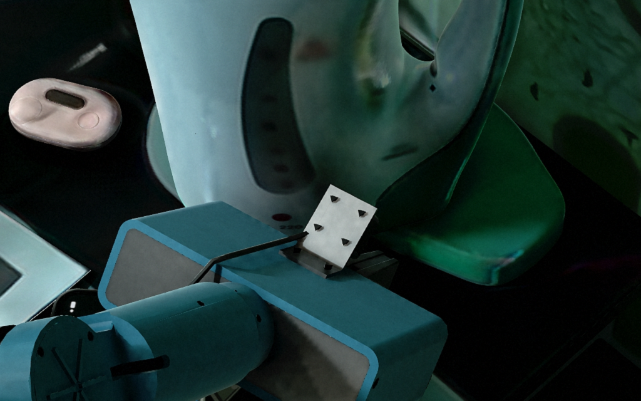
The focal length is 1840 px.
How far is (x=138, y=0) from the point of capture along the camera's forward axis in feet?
2.831

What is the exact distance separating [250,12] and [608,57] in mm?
225

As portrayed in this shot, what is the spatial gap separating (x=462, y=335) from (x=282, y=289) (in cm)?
17.5

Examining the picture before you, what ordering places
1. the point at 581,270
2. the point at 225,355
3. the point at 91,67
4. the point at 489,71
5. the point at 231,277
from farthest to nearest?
the point at 91,67
the point at 581,270
the point at 489,71
the point at 231,277
the point at 225,355

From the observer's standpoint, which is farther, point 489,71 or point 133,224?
point 489,71

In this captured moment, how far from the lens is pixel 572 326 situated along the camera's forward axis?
0.977 m

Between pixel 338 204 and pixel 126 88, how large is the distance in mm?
240

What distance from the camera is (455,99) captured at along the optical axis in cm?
93.6

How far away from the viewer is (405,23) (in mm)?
1100

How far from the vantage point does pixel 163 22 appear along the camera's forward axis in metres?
0.858

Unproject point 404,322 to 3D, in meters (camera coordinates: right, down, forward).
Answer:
(0.039, 0.056, 0.850)

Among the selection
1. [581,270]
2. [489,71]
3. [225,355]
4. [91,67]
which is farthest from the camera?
[91,67]

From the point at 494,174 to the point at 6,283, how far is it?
273 millimetres

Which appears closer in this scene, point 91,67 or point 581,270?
point 581,270

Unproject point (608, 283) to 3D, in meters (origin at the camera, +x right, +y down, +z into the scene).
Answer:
(0.156, 0.045, 0.992)

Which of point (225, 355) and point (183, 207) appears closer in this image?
point (225, 355)

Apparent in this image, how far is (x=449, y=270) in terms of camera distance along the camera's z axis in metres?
0.995

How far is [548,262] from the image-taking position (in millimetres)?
1001

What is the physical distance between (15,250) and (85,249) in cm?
3.8

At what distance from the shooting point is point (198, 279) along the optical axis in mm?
826

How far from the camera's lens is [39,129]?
1.048m

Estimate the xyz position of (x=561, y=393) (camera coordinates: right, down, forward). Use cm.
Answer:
(14.4, 11.5, 109.3)

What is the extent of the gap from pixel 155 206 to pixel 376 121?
0.168m
